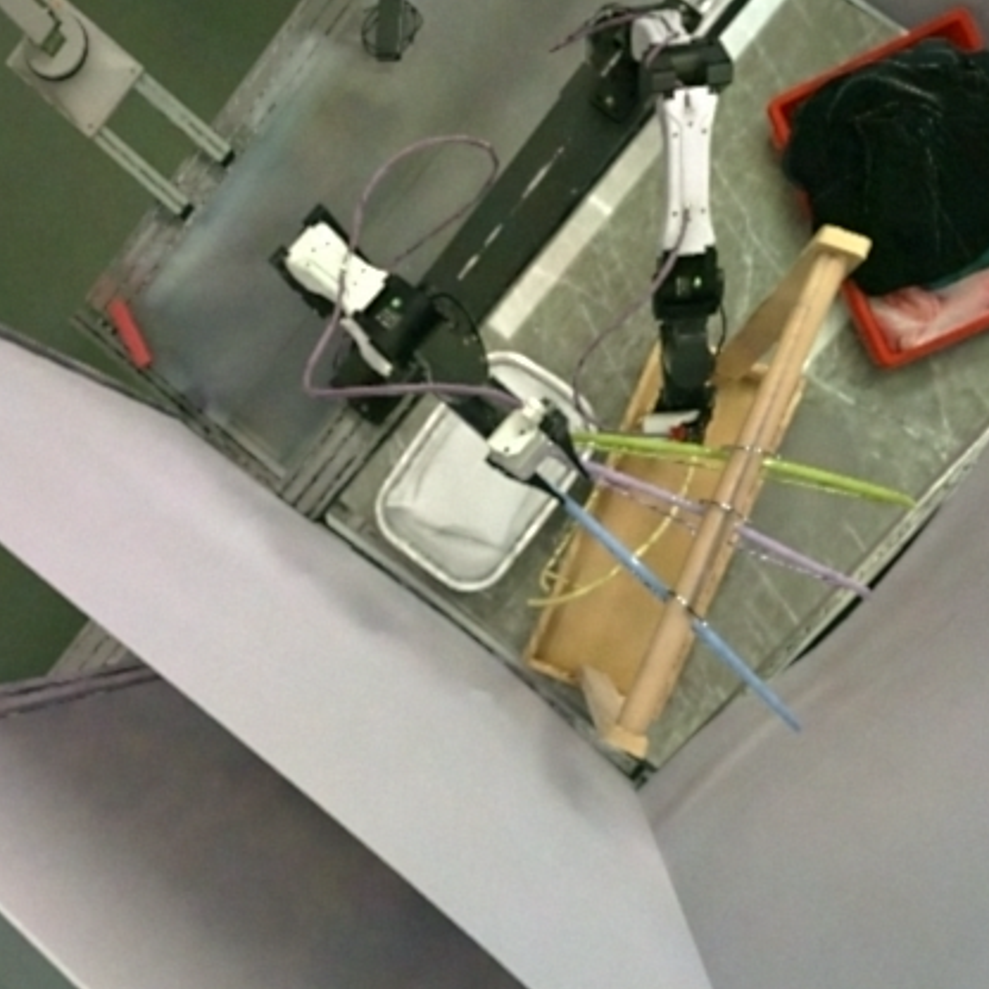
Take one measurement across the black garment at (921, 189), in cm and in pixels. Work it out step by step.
Real span ≈ 32.6 cm
Edges: (873, 59), (954, 275)
Apparent span = √((954 − 873)² + (275 − 59)²) = 231 px
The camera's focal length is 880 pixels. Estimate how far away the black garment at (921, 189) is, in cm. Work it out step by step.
Distance from the camera = focal length × real span ÷ apparent span = 880 × 32.6 ÷ 231 = 124.2 cm
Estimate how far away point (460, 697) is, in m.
1.018
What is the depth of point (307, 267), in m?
1.004
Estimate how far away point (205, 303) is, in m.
1.552
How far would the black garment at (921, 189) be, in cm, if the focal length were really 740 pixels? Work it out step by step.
Distance from the camera = focal length × real span ÷ apparent span = 740 × 32.6 ÷ 231 = 104.4 cm
